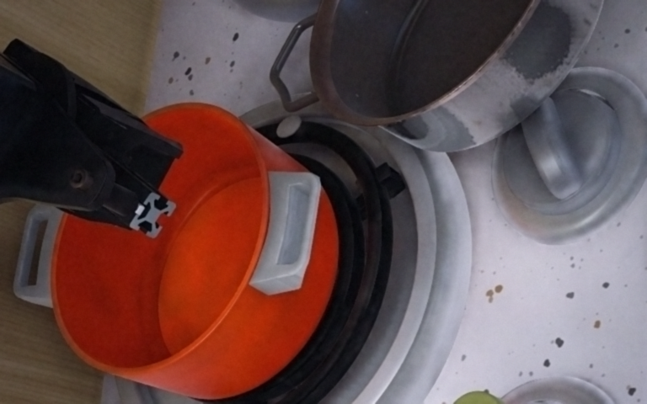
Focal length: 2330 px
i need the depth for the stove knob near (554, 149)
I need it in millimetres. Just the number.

662

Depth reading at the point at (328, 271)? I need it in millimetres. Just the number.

688

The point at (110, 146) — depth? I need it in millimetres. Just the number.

586

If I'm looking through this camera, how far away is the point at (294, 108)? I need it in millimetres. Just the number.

714

